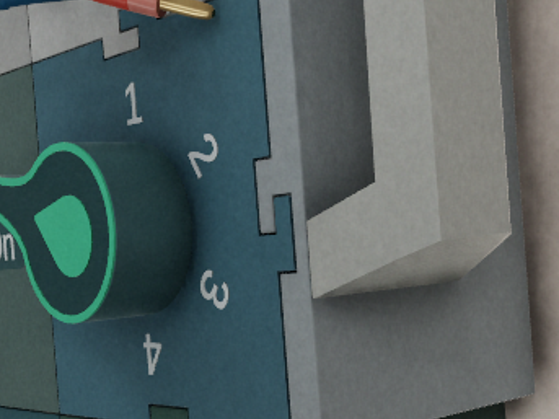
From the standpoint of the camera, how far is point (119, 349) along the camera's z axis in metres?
0.282

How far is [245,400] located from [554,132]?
0.343 feet

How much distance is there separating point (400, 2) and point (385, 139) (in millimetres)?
26

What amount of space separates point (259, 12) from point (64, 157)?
0.193 ft

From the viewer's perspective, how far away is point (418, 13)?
0.201 m

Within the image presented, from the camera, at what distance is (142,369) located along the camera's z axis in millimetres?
274

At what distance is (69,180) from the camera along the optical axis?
25.5 cm

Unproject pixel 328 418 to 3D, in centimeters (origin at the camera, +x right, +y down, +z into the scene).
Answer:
(1.0, 4.4, 22.7)

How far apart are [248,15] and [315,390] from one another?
8.2 centimetres

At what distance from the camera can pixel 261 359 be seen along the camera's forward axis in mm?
239

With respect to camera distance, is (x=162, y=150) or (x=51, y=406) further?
(x=51, y=406)

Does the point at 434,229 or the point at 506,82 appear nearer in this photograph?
the point at 434,229

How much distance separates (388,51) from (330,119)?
0.099 feet

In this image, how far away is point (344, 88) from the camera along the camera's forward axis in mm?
237

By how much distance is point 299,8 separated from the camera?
23.0 cm

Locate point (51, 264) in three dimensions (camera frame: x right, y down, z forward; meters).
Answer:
(-0.055, 0.013, 0.263)

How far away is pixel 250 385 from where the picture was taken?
242 millimetres

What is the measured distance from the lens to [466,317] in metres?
0.259

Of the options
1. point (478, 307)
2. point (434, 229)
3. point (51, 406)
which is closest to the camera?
point (434, 229)

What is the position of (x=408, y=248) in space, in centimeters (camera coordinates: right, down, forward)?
(2.4, 0.7, 20.5)

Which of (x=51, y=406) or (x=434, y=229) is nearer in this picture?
(x=434, y=229)

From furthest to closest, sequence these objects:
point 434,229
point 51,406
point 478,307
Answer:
1. point 51,406
2. point 478,307
3. point 434,229
